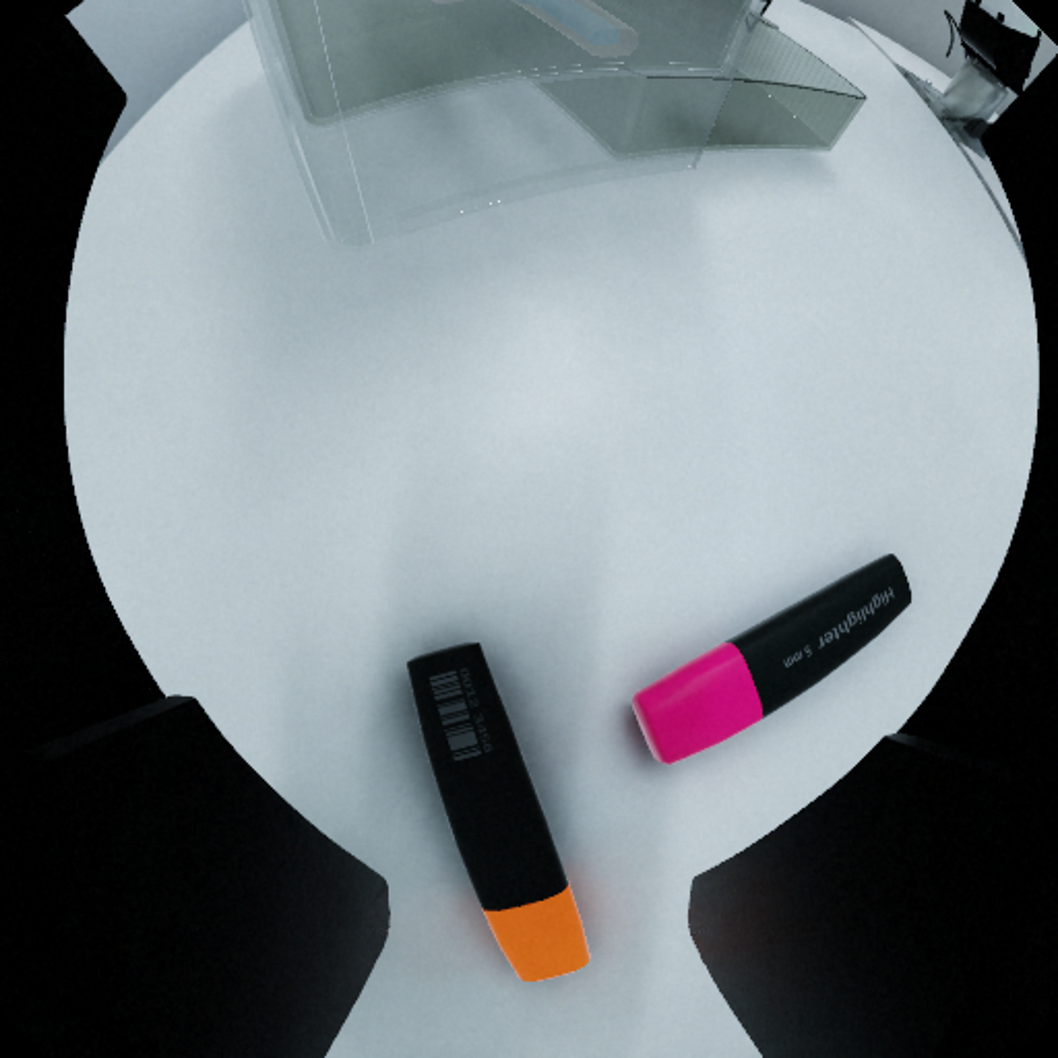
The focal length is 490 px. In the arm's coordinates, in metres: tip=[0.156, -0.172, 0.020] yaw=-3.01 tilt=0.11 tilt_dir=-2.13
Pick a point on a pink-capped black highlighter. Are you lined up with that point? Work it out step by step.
Pink-capped black highlighter: at (842, 606)
Where the gripper would land: (532, 805)
Error right in the image ≈ 0.093 m
Error up in the image ≈ 0.049 m
Image right, in the arm's axes = (cos(yaw), sin(yaw)) = (cos(-3.01), sin(-3.01)) = (-0.991, -0.131)
Image up, in the arm's axes = (-sin(yaw), cos(yaw)) = (0.131, -0.991)
Move = error right * image right + error up * image up = 0.093 * (-0.991, -0.131) + 0.049 * (0.131, -0.991) = (-0.086, -0.061) m
New position = tip + move = (0.156, -0.172) + (-0.086, -0.061) = (0.070, -0.233) m
Distance to move = sqrt((-0.086)^2 + (-0.061)^2) = 0.105 m
Lined up (within 0.02 m)? 0.105 >= 0.02, so no
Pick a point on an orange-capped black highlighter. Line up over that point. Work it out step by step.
Orange-capped black highlighter: at (492, 794)
Where the gripper would land: (532, 805)
Error right in the image ≈ -0.010 m
Error up in the image ≈ 0.004 m
Image right, in the arm's axes = (cos(yaw), sin(yaw)) = (cos(-3.01), sin(-3.01)) = (-0.991, -0.131)
Image up, in the arm's axes = (-sin(yaw), cos(yaw)) = (0.131, -0.991)
Move = error right * image right + error up * image up = -0.010 * (-0.991, -0.131) + 0.004 * (0.131, -0.991) = (0.010, -0.003) m
New position = tip + move = (0.156, -0.172) + (0.010, -0.003) = (0.166, -0.175) m
Distance to move = sqrt(0.010^2 + (-0.003)^2) = 0.010 m
Already lined up (within 0.02 m)? 0.010 < 0.02, so yes
